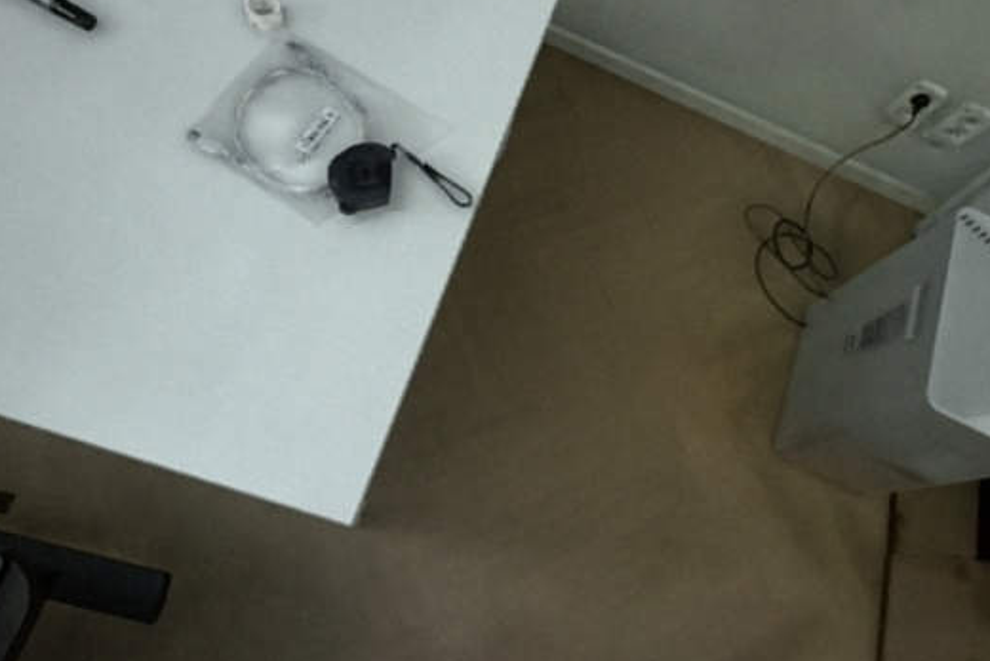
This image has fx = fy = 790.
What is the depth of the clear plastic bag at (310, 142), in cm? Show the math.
Real size: about 14.9 cm
Edges: (274, 196), (359, 70)
Apparent size = sqrt((359 - 274)^2 + (196 - 70)^2) = 152 px
Depth = focal length * real size / apparent size = 790 * 14.9 / 152 = 77.4 cm
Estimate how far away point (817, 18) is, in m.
1.446
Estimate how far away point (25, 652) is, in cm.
113.1
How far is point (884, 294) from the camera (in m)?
1.313
